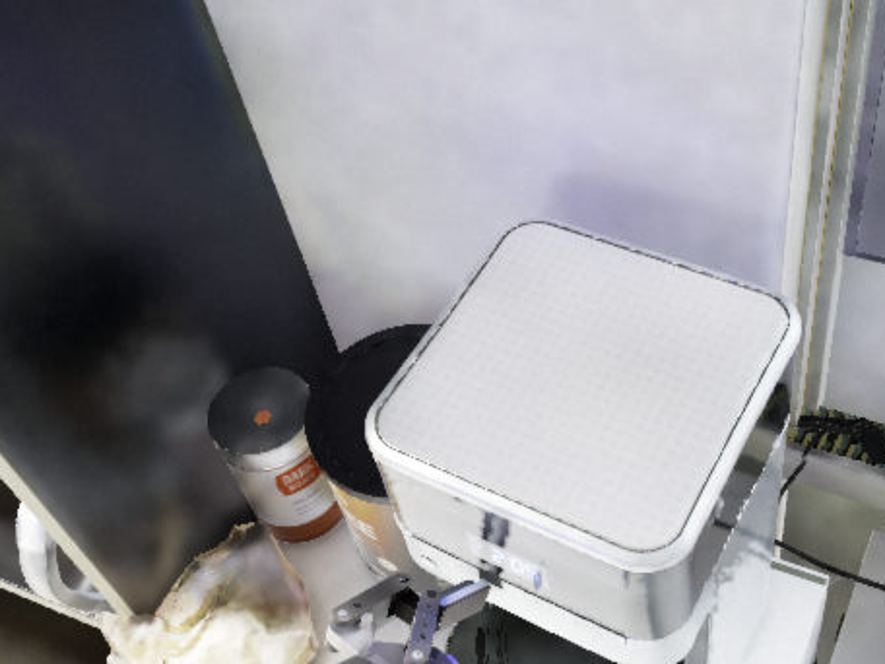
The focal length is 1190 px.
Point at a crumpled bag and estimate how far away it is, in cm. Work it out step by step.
Location: (261, 606)
Opposite edges: (103, 636), (306, 593)
Size in the image = √((306 − 103)² + (636 − 593)²) = 208 px
Real size ≈ 16.2 cm
Distance = focal length × real size ÷ size in the image = 1190 × 16.2 ÷ 208 = 92.7 cm
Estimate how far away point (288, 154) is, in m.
0.953
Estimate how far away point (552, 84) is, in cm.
76.8
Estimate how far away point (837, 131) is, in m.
0.799
